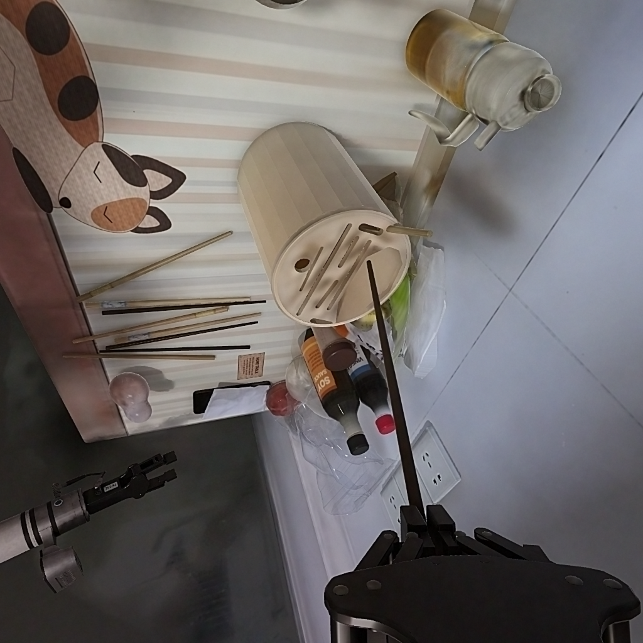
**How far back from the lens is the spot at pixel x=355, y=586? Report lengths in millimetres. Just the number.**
114

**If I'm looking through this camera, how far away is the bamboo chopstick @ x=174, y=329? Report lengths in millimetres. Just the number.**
637

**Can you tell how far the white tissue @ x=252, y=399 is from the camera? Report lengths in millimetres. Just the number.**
841

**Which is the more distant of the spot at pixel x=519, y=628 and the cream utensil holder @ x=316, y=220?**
cream utensil holder @ x=316, y=220

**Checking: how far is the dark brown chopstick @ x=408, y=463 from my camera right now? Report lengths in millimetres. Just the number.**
200

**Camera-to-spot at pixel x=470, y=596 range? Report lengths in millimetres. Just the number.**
109

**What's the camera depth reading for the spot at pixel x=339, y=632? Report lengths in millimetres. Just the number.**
109

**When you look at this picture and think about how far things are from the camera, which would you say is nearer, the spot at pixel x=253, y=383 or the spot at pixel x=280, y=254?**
spot at pixel x=280, y=254

